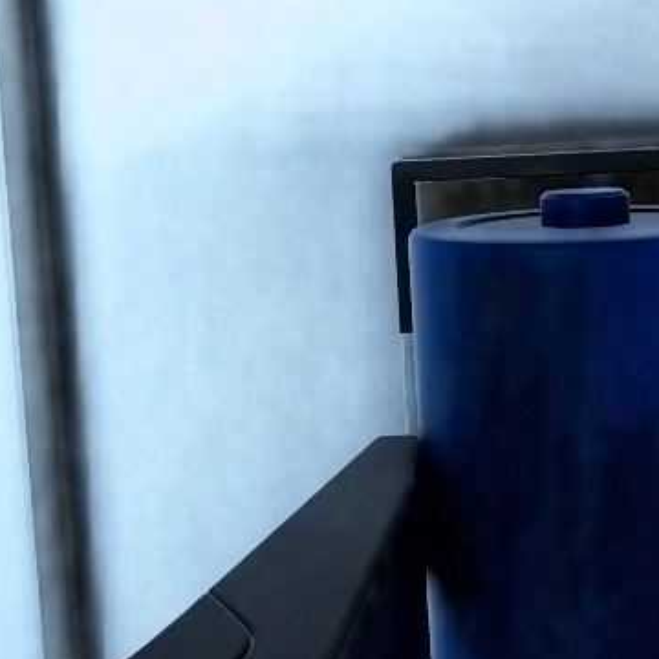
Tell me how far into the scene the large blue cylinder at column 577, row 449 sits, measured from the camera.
9.0 cm
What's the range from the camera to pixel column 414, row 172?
11.2 cm
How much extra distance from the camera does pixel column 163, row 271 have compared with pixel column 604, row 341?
5.0 cm
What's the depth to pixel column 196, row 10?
13.2 cm
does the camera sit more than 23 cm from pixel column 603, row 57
No
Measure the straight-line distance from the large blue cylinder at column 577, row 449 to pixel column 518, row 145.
5.2 cm
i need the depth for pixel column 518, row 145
13.0 cm
